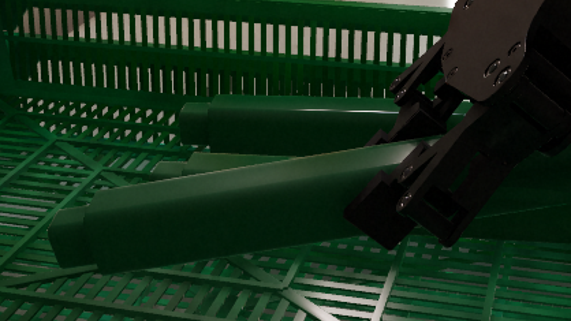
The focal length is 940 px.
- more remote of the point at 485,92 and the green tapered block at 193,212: The green tapered block at 193,212.
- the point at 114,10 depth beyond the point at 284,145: 7.6 centimeters.
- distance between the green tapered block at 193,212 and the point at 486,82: 10.2 centimeters.
